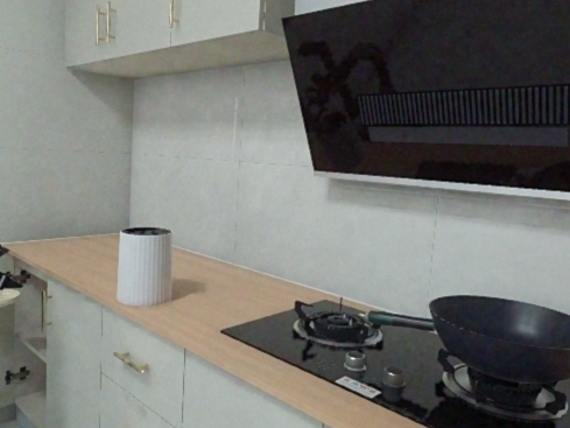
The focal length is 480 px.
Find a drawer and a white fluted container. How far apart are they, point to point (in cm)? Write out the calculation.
Drawer: at (127, 414), depth ≈ 132.8 cm
White fluted container: at (153, 267), depth ≈ 131.3 cm
Offset in the image plane ≈ 41.6 cm
Depth offset = 132.8 − 131.3 = 1.5 cm
Straight-line distance = √(offset in the image plane² + depth offset²) = √(41.6² + 1.5²) = 41.6 cm
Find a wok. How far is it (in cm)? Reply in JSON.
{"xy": [541, 344], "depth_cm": 97.8}
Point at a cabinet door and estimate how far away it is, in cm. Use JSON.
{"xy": [69, 325], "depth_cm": 157.6}
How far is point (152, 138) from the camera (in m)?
2.237
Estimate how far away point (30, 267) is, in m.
1.853
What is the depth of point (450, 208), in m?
1.256
